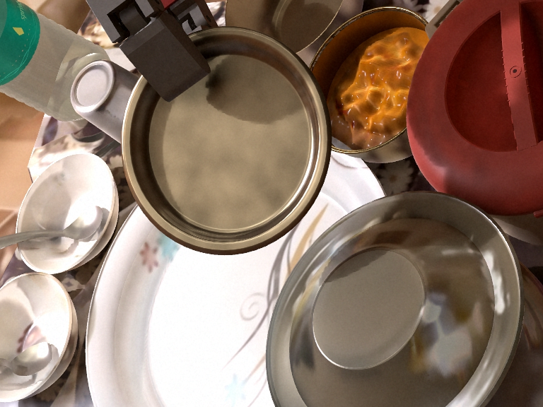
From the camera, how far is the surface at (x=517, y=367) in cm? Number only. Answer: 104.2
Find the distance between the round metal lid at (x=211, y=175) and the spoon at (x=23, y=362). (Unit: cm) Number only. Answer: 39.6
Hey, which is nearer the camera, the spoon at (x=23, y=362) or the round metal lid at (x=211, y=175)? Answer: round metal lid
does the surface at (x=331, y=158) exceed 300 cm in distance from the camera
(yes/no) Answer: no
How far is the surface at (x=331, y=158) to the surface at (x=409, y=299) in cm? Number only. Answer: 25.6
